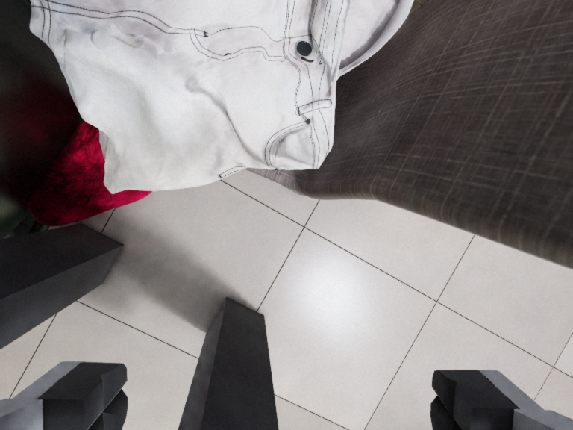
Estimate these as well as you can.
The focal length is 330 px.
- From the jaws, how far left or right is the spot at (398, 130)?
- Around 14.3 cm to the right.
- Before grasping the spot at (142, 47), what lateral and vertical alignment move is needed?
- Move 12.7 cm to the left and 17.6 cm up to align with the spot at (142, 47).
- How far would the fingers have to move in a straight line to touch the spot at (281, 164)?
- Roughly 35.3 cm.
